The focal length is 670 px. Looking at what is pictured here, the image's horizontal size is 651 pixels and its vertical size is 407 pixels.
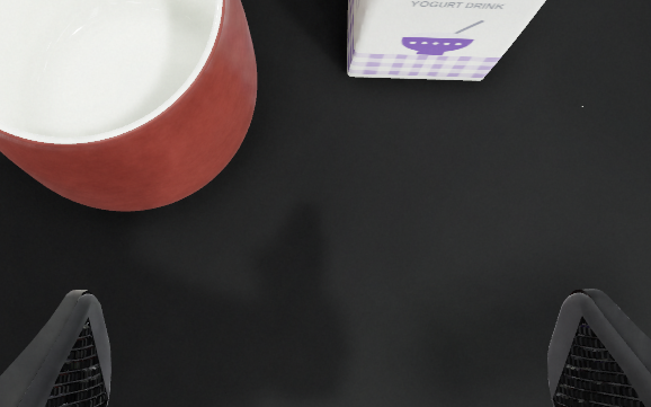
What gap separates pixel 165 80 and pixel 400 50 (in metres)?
0.089

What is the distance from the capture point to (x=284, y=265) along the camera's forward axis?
252mm

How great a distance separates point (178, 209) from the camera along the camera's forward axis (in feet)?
0.828

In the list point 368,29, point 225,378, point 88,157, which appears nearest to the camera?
point 88,157

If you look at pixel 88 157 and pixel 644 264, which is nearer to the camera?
pixel 88 157

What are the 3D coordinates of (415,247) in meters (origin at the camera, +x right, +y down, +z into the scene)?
(0.034, 0.017, 0.257)

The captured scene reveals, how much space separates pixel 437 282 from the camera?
25.5 centimetres

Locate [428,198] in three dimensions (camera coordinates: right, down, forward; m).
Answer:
(0.039, -0.002, 0.260)

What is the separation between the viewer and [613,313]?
110 millimetres

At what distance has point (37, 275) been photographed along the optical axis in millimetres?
245

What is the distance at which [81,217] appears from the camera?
9.81 inches

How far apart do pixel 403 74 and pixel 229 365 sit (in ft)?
0.423

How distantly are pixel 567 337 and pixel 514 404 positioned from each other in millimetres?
143

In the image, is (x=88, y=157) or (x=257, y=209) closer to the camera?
(x=88, y=157)

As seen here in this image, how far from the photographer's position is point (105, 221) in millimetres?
250

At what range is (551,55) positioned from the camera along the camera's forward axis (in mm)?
273

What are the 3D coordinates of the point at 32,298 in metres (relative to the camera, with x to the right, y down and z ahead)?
(-0.109, 0.035, 0.243)

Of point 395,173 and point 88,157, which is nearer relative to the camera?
point 88,157

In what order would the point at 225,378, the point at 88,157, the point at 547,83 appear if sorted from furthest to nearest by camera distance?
the point at 547,83 > the point at 225,378 > the point at 88,157

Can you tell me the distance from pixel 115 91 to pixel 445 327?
0.503ft

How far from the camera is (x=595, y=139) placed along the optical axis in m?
0.269

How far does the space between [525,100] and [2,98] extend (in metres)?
0.194

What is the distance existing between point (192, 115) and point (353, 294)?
10.3cm
